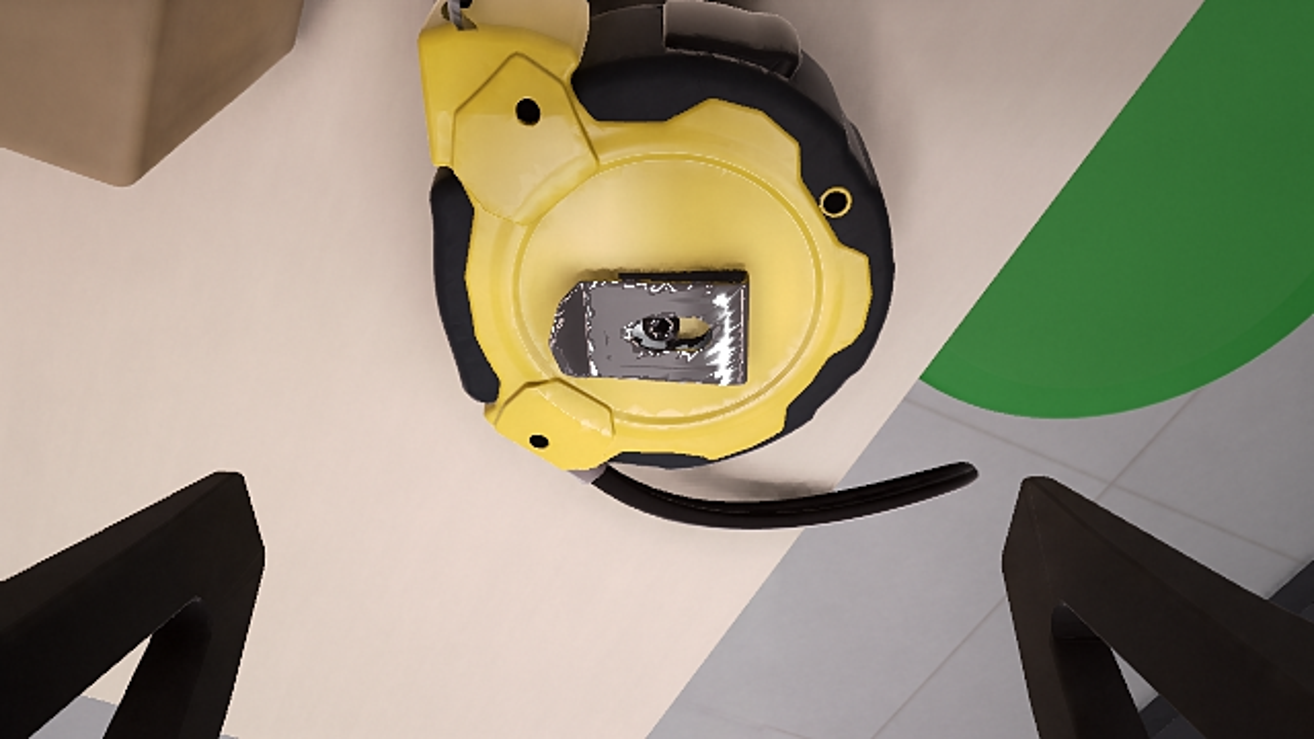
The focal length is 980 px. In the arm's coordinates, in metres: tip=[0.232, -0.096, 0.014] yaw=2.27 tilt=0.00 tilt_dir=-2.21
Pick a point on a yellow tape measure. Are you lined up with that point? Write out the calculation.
Yellow tape measure: at (653, 161)
Going straight down, the gripper lands at: (642, 255)
Offset right in the image: about 0.001 m
Offset up in the image: about 0.017 m
Image right, in the arm's axes = (cos(yaw), sin(yaw)) = (cos(2.27), sin(2.27)) = (-0.644, 0.765)
Image up, in the arm's axes = (-sin(yaw), cos(yaw)) = (-0.765, -0.644)
Move = offset right * image right + offset up * image up = 0.001 * (-0.644, 0.765) + 0.017 * (-0.765, -0.644) = (-0.014, -0.010) m
Target = tip + move = (0.232, -0.096) + (-0.014, -0.010) = (0.218, -0.106) m
Distance to move = sqrt((-0.014)^2 + (-0.010)^2) = 0.017 m
Lined up (within 0.02 m)? 0.017 < 0.02, so yes
